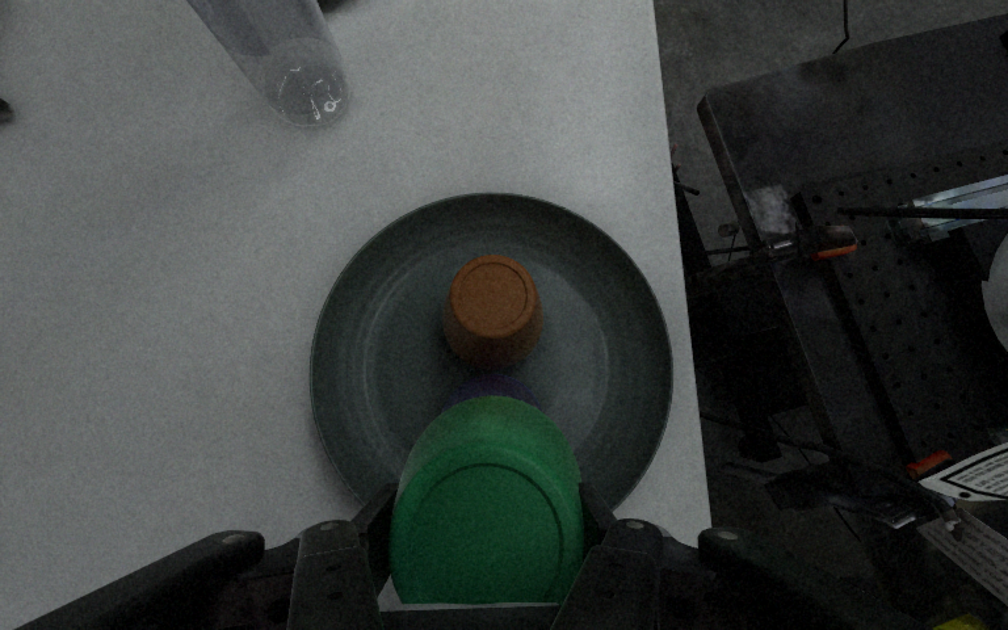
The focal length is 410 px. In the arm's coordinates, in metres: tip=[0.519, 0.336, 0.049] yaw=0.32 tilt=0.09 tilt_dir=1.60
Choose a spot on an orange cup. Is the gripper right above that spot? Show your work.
Orange cup: at (495, 289)
Spot straight below the gripper: (490, 468)
Gap right in the image ≈ 0.002 m
Gap up in the image ≈ 0.101 m
Image right, in the arm's axes = (cos(yaw), sin(yaw)) = (cos(0.32), sin(0.32)) = (0.949, 0.315)
Image up, in the arm's axes = (-sin(yaw), cos(yaw)) = (-0.315, 0.949)
Move = gap right * image right + gap up * image up = 0.002 * (0.949, 0.315) + 0.101 * (-0.315, 0.949) = (-0.030, 0.096) m
New position = tip + move = (0.519, 0.336) + (-0.030, 0.096) = (0.489, 0.432) m
Length of the move = sqrt((-0.030)^2 + 0.096^2) = 0.101 m
Lined up (within 0.02 m)? 0.101 >= 0.02, so no
